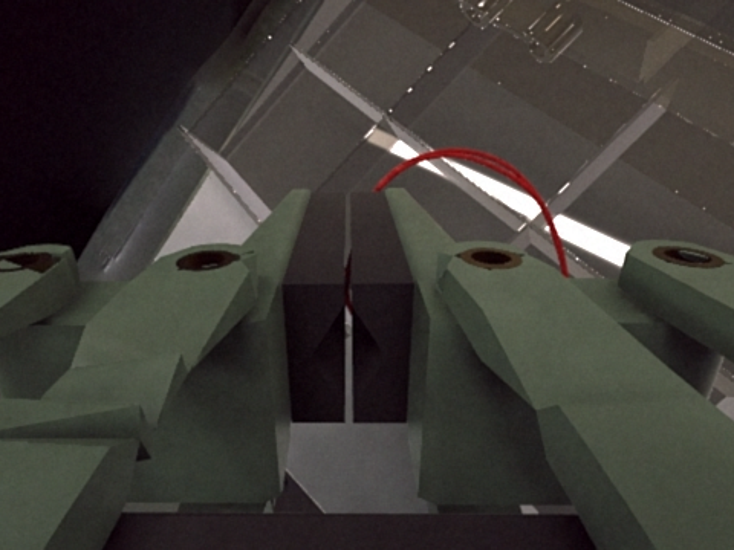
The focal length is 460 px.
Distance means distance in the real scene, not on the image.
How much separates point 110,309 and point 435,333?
29mm

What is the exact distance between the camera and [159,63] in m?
1.046

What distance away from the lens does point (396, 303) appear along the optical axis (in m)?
0.057

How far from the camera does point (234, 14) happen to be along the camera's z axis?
1.090 meters

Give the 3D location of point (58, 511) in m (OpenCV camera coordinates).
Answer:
(-0.013, 0.010, 0.019)

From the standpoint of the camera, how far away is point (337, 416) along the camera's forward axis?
63 mm

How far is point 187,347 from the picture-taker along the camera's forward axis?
0.110ft

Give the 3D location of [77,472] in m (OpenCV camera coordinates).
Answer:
(-0.014, 0.009, 0.021)

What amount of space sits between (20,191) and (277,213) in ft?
3.737

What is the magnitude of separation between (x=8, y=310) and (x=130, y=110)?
3.960 ft

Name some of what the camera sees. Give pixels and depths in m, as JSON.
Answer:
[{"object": "red string bracelet", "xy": [419, 158], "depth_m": 0.118}]

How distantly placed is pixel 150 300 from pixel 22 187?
1.172 meters

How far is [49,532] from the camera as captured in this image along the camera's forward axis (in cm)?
1.8

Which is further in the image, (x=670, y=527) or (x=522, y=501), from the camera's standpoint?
(x=522, y=501)

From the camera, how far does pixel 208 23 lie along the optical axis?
105.5 centimetres

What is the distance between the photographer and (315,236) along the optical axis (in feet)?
0.237

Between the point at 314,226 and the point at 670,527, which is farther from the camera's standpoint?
the point at 314,226

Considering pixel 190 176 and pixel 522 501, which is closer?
pixel 522 501
